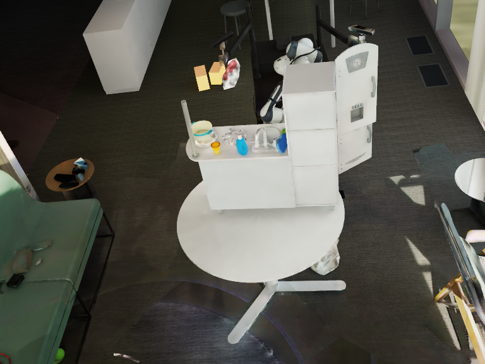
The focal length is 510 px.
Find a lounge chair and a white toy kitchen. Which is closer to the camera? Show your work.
Lounge chair: pixel (472, 261), depth ≈ 274.4 cm
White toy kitchen: pixel (320, 98), depth ≈ 247.1 cm
Depths: 247.1 < 274.4
Closer: white toy kitchen
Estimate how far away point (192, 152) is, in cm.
285.9
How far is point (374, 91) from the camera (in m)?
2.800
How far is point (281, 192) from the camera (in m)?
2.897
